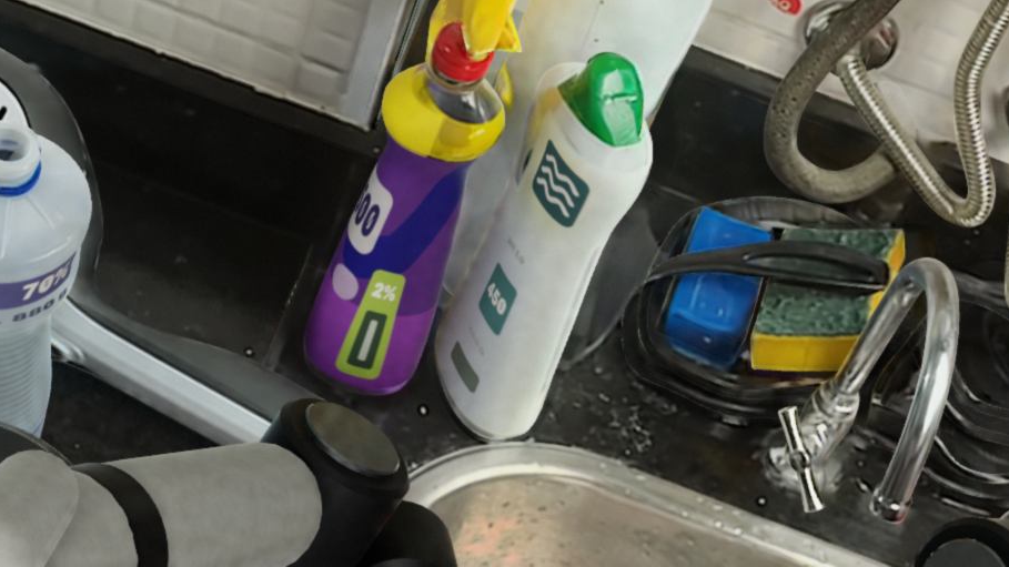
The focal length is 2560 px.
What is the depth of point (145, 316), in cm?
141.4
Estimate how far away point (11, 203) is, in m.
1.14
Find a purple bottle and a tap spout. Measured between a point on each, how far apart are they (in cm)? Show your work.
Purple bottle: pixel (430, 135), depth: about 129.5 cm
Tap spout: pixel (914, 437), depth: about 126.3 cm
Gap in the image plane: about 28.2 cm
Depth gap = 129.5 - 126.3 = 3.2 cm
Distance = sqrt(gap in the image plane^2 + depth gap^2) = sqrt(28.2^2 + 3.2^2) = 28.4 cm
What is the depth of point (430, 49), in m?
1.34
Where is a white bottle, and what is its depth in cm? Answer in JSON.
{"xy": [502, 294], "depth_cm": 137.2}
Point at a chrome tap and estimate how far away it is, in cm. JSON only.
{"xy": [817, 413], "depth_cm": 144.2}
